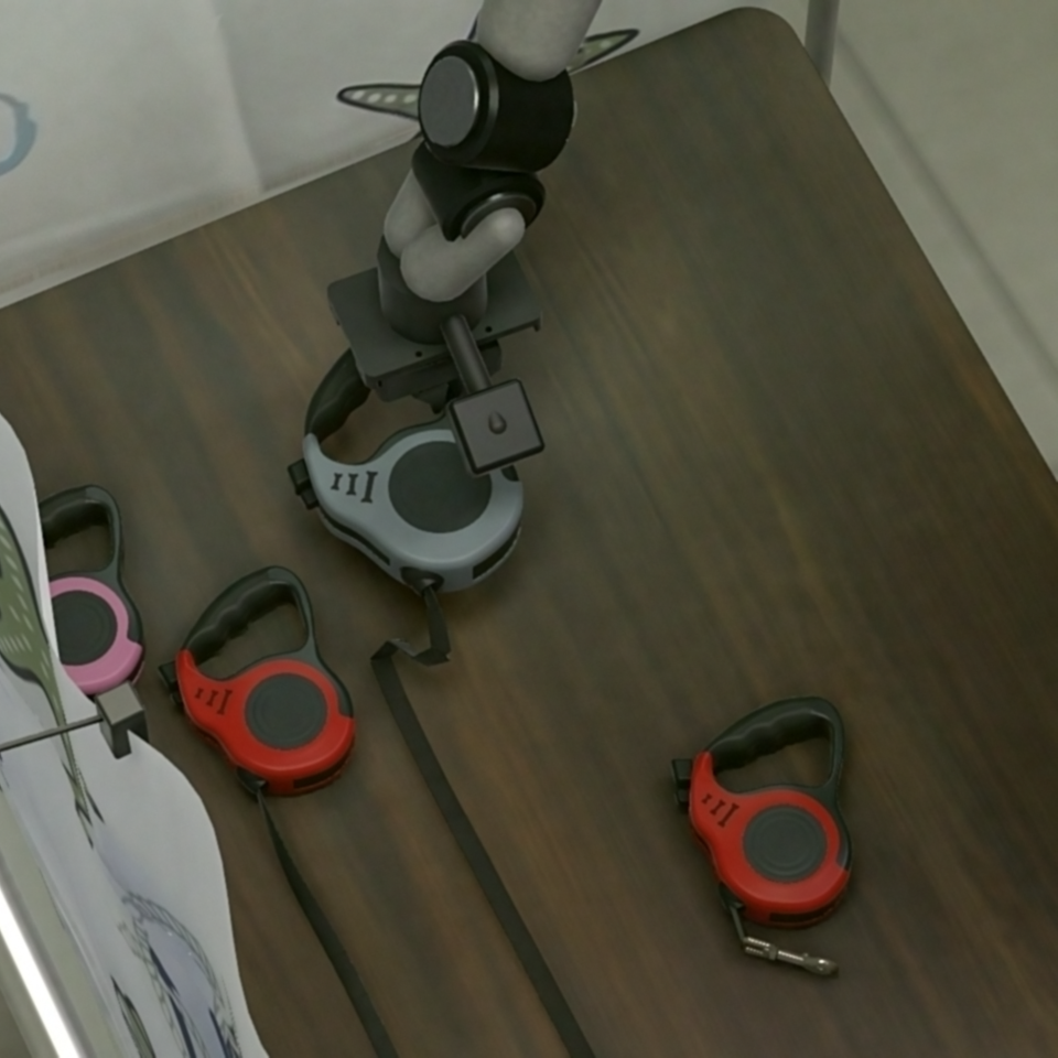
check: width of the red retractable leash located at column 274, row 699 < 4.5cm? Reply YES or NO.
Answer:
NO
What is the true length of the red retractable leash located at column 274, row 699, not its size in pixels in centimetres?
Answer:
12cm
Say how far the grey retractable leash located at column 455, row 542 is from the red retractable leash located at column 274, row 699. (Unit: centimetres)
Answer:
14cm
